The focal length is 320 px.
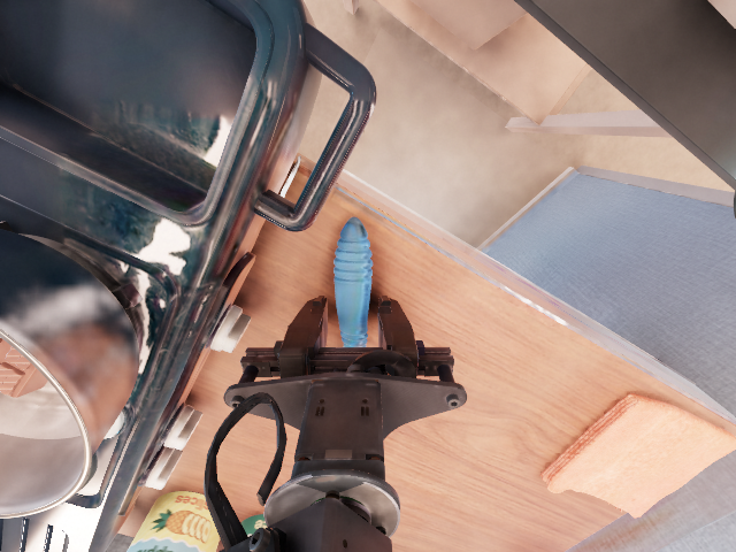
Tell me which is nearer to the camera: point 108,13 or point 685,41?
point 108,13

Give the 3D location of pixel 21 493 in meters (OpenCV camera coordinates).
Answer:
(-0.141, 0.088, 0.128)

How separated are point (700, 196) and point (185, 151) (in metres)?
0.752

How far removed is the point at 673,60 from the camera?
0.484ft

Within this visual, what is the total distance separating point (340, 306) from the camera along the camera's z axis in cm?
17.8

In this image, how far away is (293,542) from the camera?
7.9 centimetres

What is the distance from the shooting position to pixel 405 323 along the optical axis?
0.524 feet

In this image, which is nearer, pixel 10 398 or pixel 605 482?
pixel 10 398

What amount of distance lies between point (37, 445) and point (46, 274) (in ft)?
0.316

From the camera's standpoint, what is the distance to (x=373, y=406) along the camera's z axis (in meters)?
0.116

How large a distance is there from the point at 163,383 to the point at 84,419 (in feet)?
0.206

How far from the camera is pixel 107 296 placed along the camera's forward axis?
12.6 cm

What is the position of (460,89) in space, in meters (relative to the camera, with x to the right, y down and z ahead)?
(0.225, -0.454, 0.768)

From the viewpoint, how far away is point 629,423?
228 mm

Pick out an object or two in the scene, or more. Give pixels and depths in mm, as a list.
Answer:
- orange cloth [602, 465]: 248 mm

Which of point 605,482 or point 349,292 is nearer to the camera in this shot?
point 349,292

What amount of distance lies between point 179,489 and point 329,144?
31.8 centimetres

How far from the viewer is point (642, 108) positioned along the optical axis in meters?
0.162
